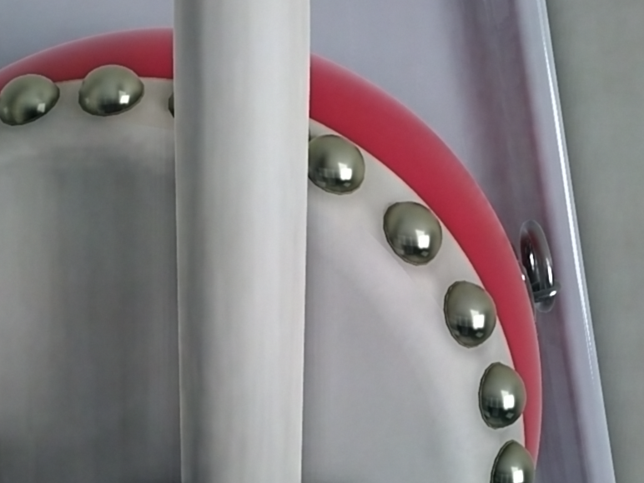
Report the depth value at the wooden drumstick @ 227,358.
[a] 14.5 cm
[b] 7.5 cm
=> b
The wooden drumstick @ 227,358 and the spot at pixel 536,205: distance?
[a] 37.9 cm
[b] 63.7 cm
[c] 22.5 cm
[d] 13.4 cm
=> d
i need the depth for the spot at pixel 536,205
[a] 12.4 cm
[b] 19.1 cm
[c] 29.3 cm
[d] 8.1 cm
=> b
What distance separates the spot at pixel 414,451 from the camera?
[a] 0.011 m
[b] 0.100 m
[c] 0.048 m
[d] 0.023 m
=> b
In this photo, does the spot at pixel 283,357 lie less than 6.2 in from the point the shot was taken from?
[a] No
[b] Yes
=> b
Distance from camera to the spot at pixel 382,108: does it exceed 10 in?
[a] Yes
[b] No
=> b
